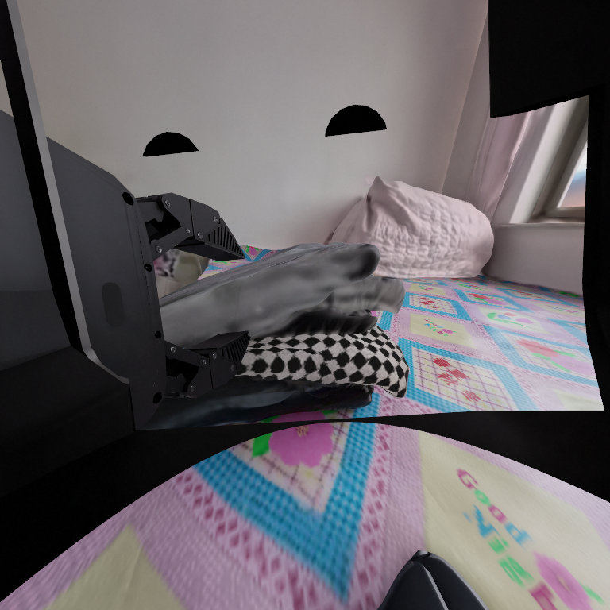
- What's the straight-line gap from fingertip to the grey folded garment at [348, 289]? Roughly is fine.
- From the fingertips, the distance to the grey folded garment comes to 12 cm.
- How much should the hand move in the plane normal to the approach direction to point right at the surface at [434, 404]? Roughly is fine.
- Lining the jaws up with the surface at [434, 404] requires a translation of 27 cm right and 18 cm down.
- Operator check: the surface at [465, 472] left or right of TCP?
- With respect to the fingers, the surface at [465, 472] is located on the right.
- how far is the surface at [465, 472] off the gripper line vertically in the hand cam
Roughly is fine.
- The vertical component of the surface at [465, 472]'s offset from the gripper axis, in the wrist image, is 20 cm down.
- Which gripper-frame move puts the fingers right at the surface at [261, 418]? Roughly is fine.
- The arm brings its fingertips to the surface at [261, 418] by translating the gripper 1 cm right, 17 cm down and 4 cm forward.
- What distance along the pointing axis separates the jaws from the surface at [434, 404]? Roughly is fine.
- For the fingertips to be even with the surface at [434, 404], the arm must advance 12 cm.
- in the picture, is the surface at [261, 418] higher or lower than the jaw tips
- In the picture, the surface at [261, 418] appears lower than the jaw tips.
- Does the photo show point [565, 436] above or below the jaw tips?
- In the photo, point [565, 436] is below the jaw tips.
